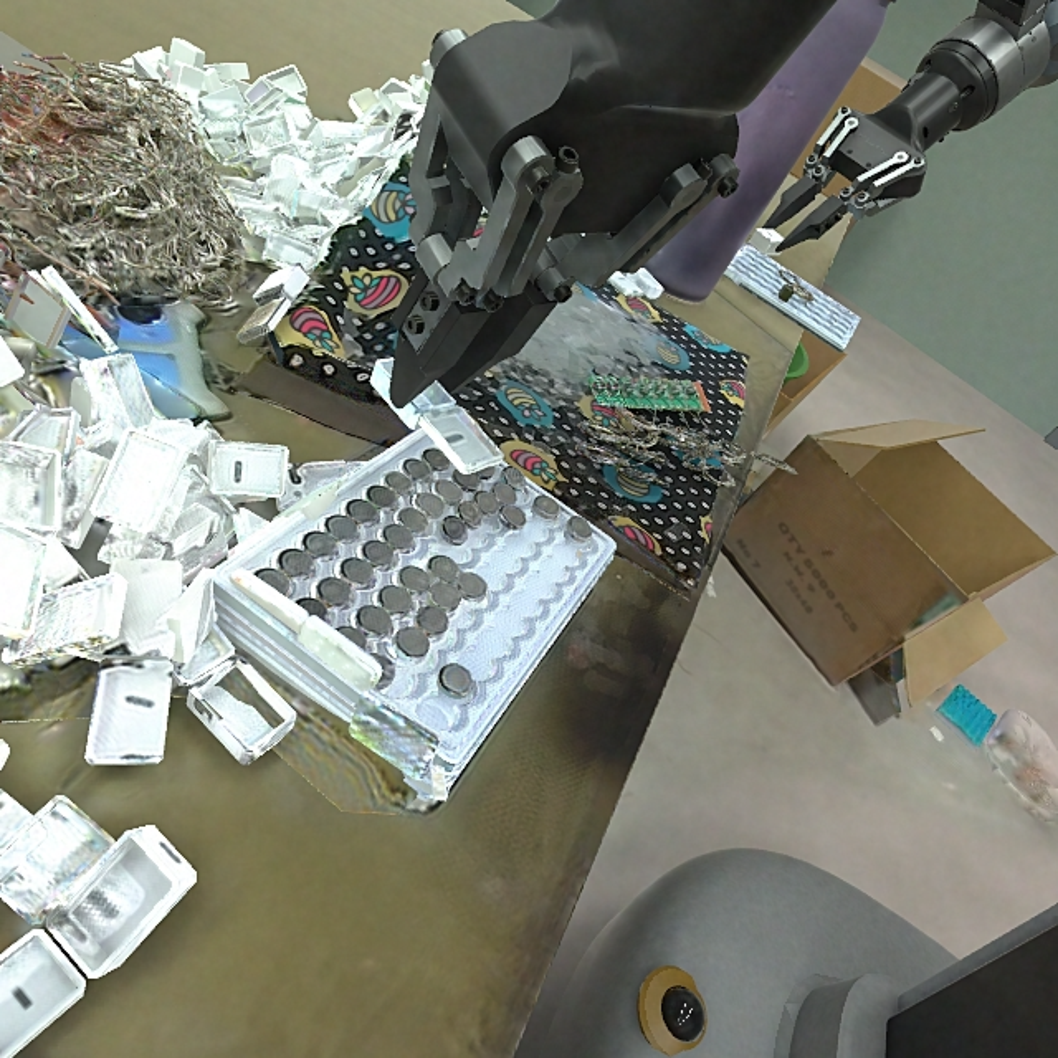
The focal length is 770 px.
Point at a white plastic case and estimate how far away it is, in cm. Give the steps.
Pixel: (126, 906)
Endpoints: (88, 871), (151, 929)
Apparent size = sqrt((151 - 88)^2 + (929 - 871)^2) = 86 px
Actual size ≈ 2.0 cm
Depth = focal length * actual size / apparent size = 770 * 2.0 / 86 = 17.9 cm
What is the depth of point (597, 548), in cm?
30.8
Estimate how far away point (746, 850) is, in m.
0.858
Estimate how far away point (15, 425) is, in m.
0.243
